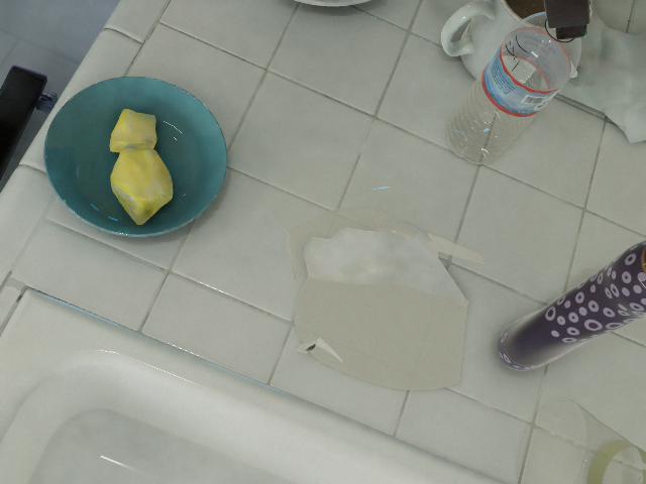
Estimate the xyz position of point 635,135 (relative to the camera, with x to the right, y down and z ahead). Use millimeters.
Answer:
(321, -109, 811)

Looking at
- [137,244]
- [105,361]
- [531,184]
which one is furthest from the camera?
[531,184]

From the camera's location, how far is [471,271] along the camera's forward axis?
718 mm

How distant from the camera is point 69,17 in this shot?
1776 mm

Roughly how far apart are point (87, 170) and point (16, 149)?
1.07 m

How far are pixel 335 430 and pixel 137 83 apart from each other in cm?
33.3

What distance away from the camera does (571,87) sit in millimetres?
806

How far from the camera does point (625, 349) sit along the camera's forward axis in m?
0.72

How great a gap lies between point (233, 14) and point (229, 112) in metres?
0.11

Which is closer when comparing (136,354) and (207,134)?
(136,354)

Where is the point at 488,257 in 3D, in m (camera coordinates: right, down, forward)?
(0.152, 0.014, 0.726)

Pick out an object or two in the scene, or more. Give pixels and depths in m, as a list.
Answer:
- plastic bag (396, 303): 0.688 m
- purple dish soap bottle (563, 317): 0.582 m
- clear plastic water bottle (473, 121): 0.703 m

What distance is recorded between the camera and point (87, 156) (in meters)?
0.67

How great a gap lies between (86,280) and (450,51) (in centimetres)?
40.6

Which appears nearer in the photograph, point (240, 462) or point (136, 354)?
point (136, 354)

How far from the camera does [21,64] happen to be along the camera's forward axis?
1.71m

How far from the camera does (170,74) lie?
0.73 meters

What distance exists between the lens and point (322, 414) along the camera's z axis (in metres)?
0.64
